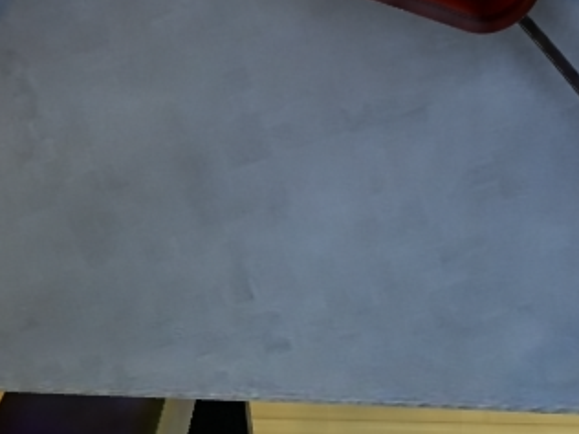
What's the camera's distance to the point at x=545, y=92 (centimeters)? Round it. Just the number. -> 29
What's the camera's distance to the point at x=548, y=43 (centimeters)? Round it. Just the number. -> 27
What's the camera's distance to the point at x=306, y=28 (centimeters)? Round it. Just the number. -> 29
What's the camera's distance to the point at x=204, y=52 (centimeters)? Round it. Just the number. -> 29
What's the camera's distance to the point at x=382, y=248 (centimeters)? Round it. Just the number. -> 31
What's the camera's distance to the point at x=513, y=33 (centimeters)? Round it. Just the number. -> 29
